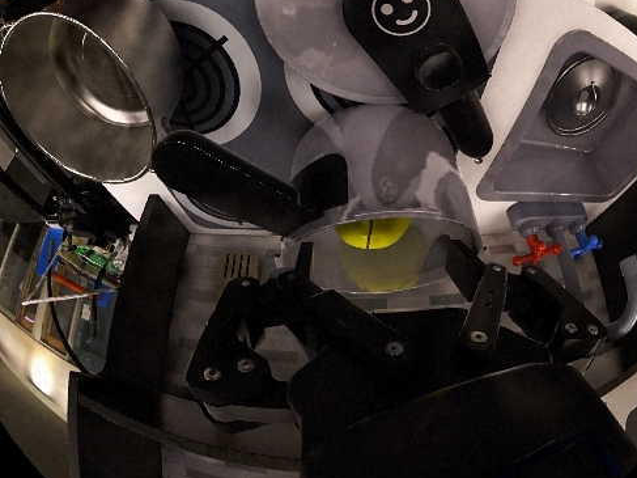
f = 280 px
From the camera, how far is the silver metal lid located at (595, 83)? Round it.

Maybe 7 in.

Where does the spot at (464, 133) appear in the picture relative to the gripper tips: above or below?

In the picture, the spot at (464, 133) is above the gripper tips.

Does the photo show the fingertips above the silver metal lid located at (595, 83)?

No.

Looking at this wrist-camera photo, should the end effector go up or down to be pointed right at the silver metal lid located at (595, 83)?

Shift up, then it points at the silver metal lid located at (595, 83).

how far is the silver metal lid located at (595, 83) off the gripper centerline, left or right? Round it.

10 in right to line up with the silver metal lid located at (595, 83).

